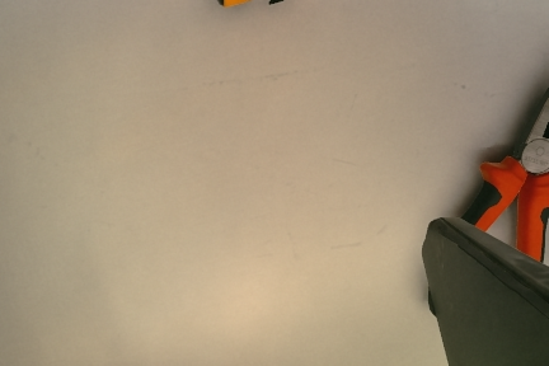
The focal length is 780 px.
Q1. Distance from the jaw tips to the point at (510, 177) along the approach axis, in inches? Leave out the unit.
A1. 6.5

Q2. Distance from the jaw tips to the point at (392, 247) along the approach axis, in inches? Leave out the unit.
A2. 5.9

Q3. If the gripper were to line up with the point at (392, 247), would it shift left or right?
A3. right

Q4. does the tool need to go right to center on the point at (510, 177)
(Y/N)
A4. Y.

